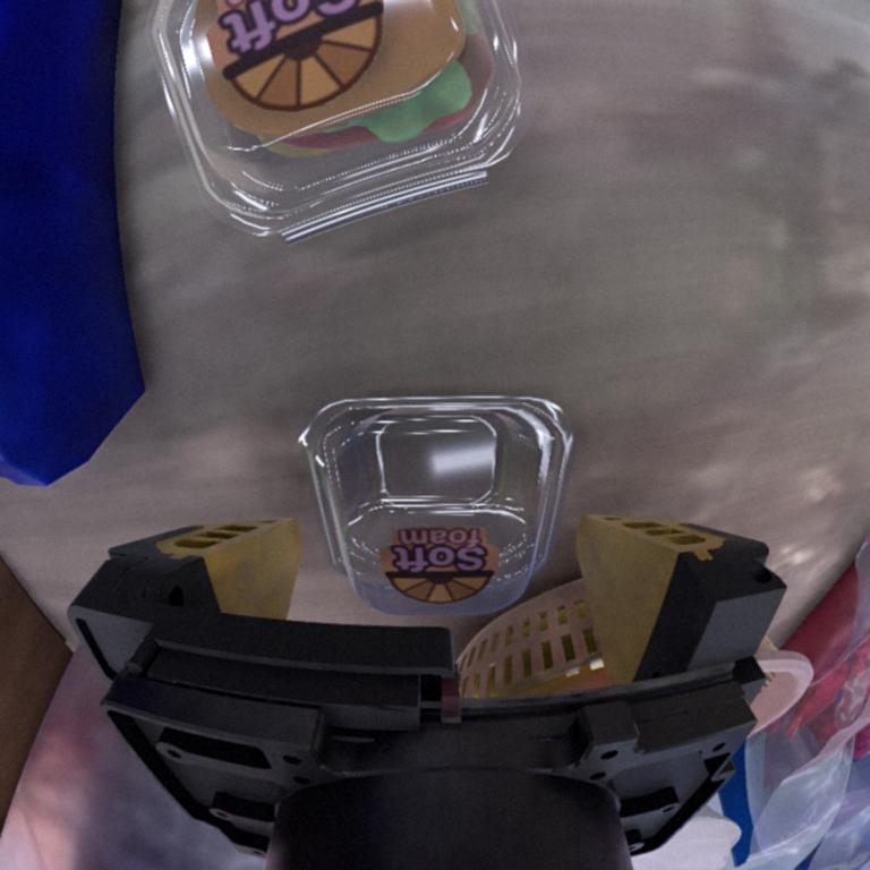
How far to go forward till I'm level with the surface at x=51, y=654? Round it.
0.04m
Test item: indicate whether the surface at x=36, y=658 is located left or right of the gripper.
left
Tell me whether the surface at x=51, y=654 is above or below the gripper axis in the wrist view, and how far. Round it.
down 0.16m
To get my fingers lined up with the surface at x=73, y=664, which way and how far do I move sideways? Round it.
left 0.30m
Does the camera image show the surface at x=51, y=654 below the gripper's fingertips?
yes
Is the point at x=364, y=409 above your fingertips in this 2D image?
yes
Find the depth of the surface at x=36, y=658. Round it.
0.22m
